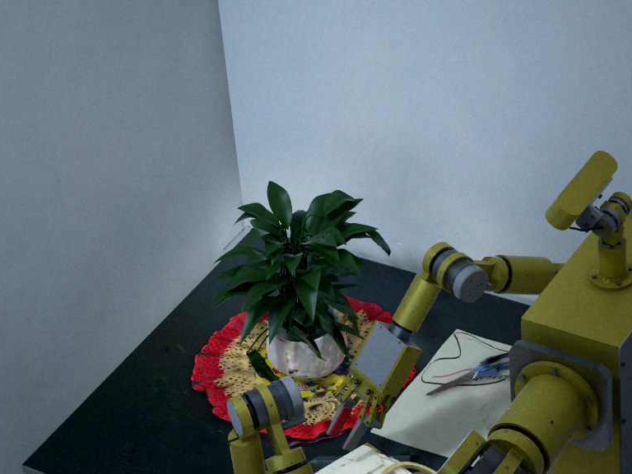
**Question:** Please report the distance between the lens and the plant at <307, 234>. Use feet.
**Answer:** Approximately 14.8 ft

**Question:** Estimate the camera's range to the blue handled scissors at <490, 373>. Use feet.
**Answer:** Approximately 14.8 ft

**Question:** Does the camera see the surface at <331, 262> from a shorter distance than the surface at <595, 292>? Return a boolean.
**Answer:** False

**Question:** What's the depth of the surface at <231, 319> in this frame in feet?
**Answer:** Approximately 15.4 ft

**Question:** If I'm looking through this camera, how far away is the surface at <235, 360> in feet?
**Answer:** Approximately 15.1 ft

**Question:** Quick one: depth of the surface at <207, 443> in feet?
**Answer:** Approximately 14.6 ft

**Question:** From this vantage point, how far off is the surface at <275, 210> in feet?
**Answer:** Approximately 14.7 ft

